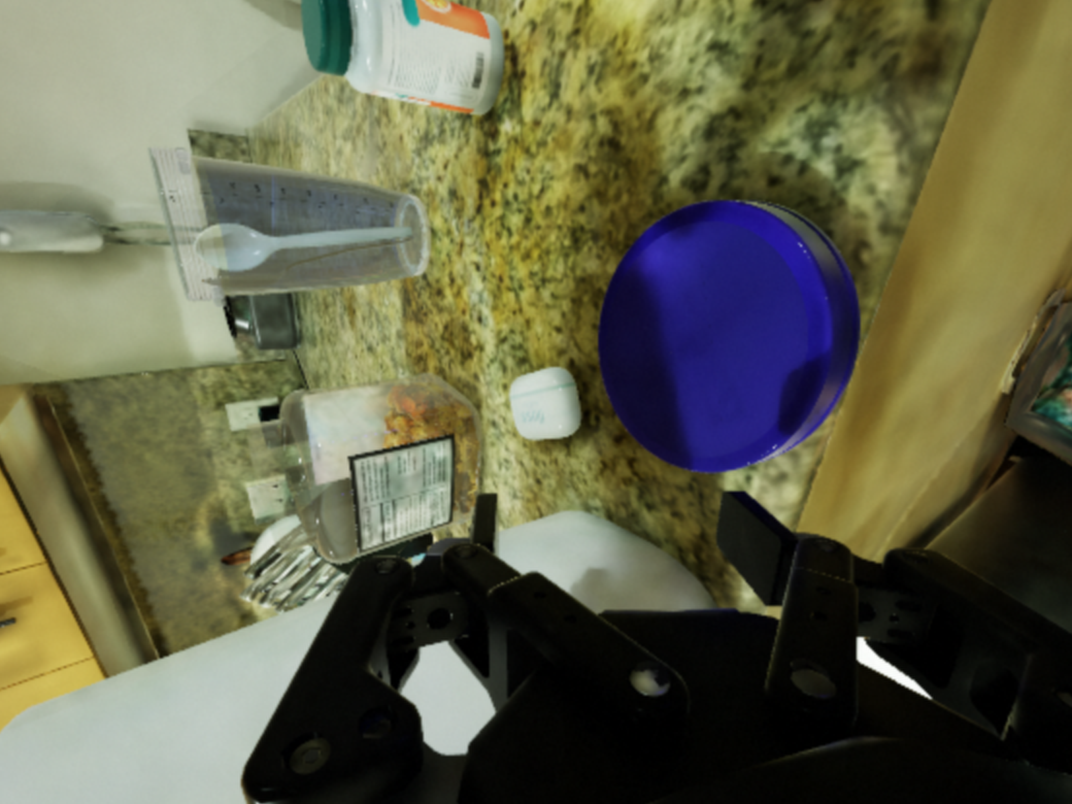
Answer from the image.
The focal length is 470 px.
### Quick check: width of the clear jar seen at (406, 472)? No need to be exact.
The width of the clear jar seen at (406, 472) is 0.14 m.

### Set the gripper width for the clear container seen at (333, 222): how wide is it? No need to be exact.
From the image, the width of the clear container seen at (333, 222) is estimated at 0.09 m.

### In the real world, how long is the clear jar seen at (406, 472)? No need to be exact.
Lengthwise, the clear jar seen at (406, 472) comes in at around 0.20 m.

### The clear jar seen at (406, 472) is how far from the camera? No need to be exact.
In camera coordinates, the clear jar seen at (406, 472) has a depth of 0.37 m.

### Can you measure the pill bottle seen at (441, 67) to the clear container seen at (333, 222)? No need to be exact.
A string stretched from the pill bottle seen at (441, 67) to the clear container seen at (333, 222) would measure 0.14 m.

